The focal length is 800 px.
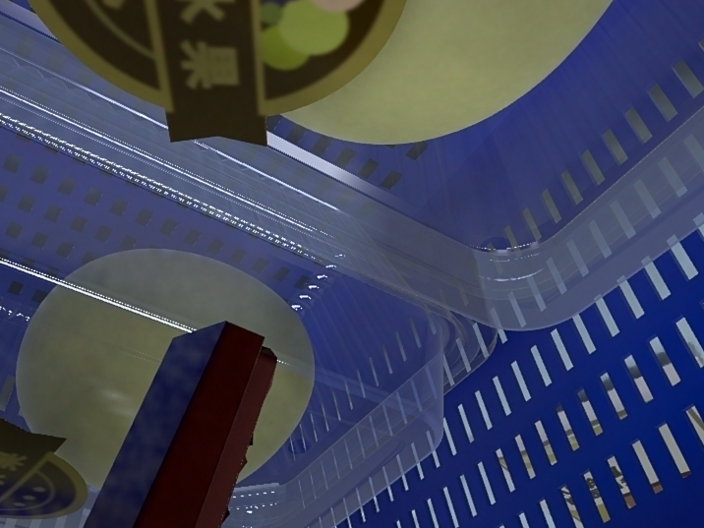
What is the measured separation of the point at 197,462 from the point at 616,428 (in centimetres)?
13.0

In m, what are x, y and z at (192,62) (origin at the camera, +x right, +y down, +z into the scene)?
(-0.022, -0.028, 0.111)

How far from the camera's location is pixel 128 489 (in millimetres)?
74

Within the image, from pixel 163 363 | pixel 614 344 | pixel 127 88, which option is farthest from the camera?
pixel 614 344

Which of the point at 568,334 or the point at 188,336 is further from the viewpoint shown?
the point at 568,334

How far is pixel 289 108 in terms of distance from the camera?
11.7 cm

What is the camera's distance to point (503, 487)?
19.9 cm

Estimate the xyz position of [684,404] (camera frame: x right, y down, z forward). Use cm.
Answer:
(6.8, 2.9, 16.4)

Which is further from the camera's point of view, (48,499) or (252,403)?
(48,499)

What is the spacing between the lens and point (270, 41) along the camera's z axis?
0.108 meters

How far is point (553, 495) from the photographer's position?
18.7 centimetres

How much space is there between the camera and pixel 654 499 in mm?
166

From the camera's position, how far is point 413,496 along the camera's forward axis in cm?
22.6

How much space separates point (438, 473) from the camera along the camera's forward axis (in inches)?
8.63

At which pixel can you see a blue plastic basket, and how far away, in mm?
[674,513], 161 mm

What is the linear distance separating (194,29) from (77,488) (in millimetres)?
121

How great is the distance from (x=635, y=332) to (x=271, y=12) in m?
0.113
